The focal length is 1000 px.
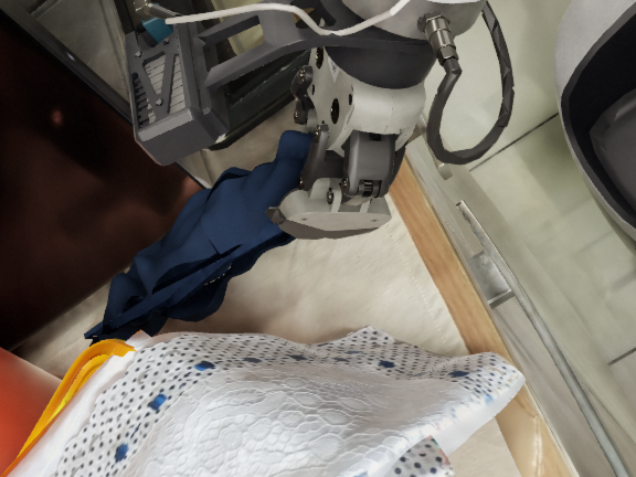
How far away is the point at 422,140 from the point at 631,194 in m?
0.514

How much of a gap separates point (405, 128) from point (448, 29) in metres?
0.074

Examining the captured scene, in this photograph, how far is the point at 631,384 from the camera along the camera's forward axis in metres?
1.431

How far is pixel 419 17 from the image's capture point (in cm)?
42.6

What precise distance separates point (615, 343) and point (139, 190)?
1.015 m

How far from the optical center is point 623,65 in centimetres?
135.3

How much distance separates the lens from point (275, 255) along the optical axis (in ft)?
2.088

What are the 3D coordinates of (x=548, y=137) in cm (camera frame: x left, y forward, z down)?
(-39.8, 173.3, -17.5)

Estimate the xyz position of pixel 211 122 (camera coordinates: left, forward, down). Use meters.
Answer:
(0.047, 0.442, -0.052)

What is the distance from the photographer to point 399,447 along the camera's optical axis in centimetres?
39.0

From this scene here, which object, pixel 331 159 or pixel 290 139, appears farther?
pixel 290 139

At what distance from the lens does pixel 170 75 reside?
1.465ft

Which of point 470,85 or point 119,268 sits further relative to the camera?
point 470,85

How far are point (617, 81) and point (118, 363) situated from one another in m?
1.057

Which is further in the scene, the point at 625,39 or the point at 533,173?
the point at 533,173

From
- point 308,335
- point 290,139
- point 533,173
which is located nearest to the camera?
point 290,139

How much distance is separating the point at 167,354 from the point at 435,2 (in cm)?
20.3

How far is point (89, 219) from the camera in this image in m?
0.645

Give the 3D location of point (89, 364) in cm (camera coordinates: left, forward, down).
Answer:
(11.5, 50.2, 6.4)

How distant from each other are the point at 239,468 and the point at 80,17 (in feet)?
1.719

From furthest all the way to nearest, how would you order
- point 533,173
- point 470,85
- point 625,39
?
point 470,85 > point 533,173 > point 625,39

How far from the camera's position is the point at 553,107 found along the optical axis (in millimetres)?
1759

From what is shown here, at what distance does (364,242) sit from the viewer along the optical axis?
1.975ft
